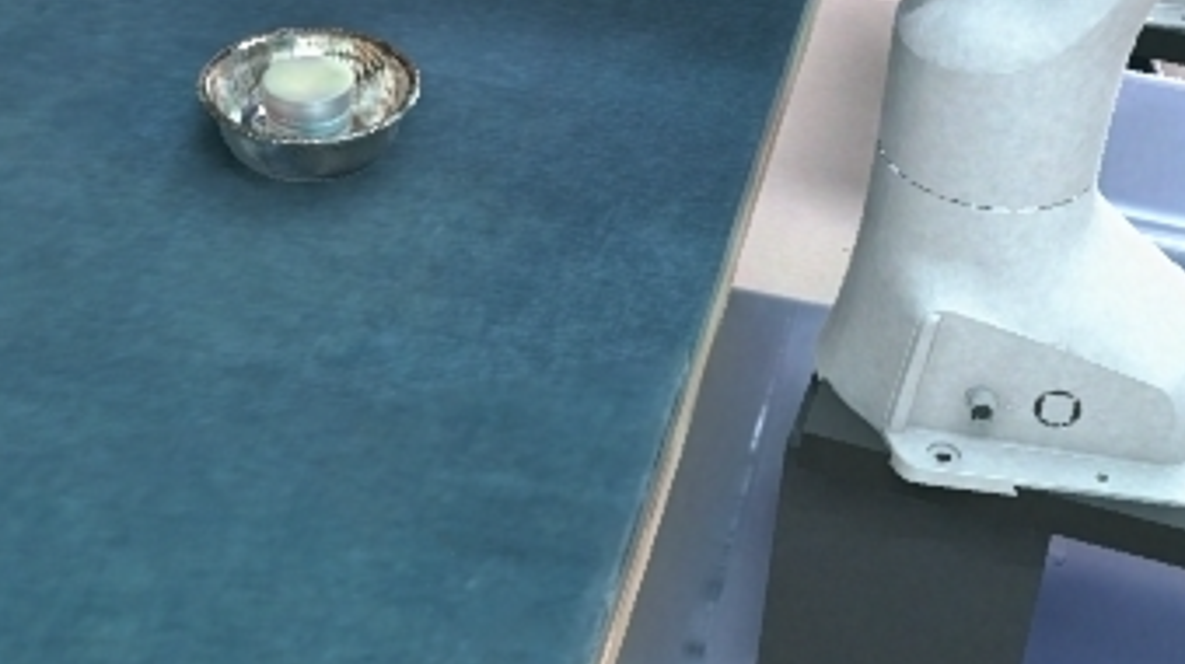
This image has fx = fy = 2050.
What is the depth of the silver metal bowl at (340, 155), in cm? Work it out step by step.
Real size ≈ 12.2 cm
Edges: (203, 104), (412, 104)
Size in pixels = 412 - 203 = 209 px
Distance = focal length · real size / size in pixels = 2050 · 12.2 / 209 = 119.7 cm
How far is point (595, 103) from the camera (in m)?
1.326
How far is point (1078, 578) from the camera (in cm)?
130.0
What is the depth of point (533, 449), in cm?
104.0
